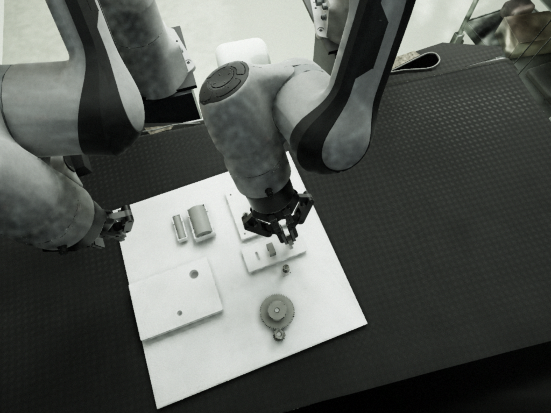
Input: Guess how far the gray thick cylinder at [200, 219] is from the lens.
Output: 743 mm.
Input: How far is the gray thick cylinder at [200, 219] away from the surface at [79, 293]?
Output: 265 mm.
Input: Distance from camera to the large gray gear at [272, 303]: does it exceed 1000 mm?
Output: No.
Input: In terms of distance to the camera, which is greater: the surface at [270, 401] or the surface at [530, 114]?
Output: The surface at [530, 114].
